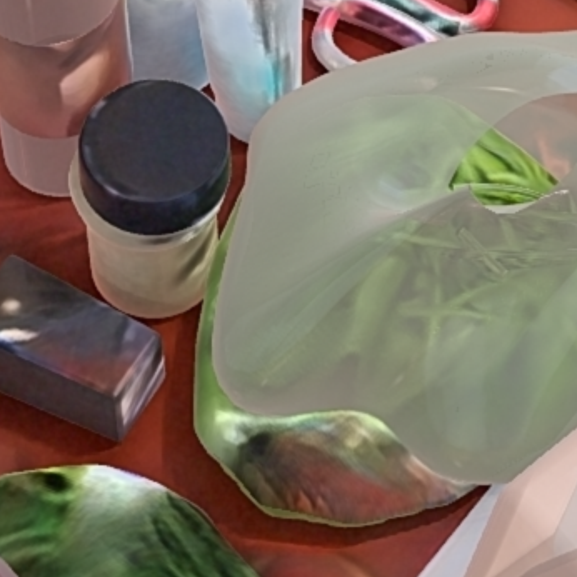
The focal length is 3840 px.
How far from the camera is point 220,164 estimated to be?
5.238 ft

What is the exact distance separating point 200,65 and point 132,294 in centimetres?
12.3

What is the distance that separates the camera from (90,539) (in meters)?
1.592

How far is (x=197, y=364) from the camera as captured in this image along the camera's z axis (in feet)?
5.352

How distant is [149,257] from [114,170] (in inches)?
2.08

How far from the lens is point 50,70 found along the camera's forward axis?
64.10 inches

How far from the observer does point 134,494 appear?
161.3 centimetres

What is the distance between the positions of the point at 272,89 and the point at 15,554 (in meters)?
0.242

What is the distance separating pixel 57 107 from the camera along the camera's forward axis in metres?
1.652

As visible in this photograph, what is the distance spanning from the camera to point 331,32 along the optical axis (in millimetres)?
1747

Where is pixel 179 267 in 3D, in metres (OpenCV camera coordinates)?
(-0.047, -0.009, 1.646)

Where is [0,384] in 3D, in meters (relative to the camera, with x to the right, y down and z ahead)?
(-0.124, 0.041, 1.654)

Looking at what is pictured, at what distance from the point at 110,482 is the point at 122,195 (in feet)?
0.405

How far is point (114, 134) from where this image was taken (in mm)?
1606

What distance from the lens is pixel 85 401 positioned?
162.8 cm

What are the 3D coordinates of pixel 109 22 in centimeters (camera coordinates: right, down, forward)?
(-7.6, -11.3, 162.2)

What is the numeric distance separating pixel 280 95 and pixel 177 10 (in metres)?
0.060

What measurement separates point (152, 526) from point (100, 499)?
25 millimetres
